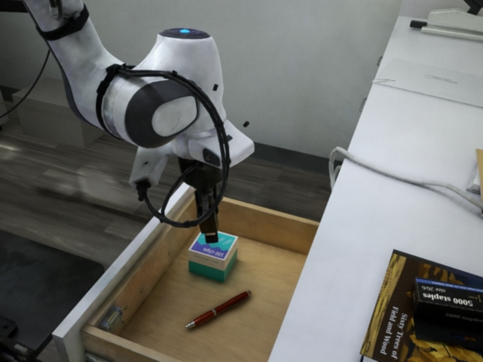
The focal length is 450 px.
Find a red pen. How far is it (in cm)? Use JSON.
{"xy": [233, 302], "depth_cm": 79.1}
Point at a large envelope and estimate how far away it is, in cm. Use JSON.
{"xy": [422, 83], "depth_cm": 126.7}
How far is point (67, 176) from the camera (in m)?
2.343
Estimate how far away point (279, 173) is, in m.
2.445
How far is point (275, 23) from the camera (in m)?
2.114
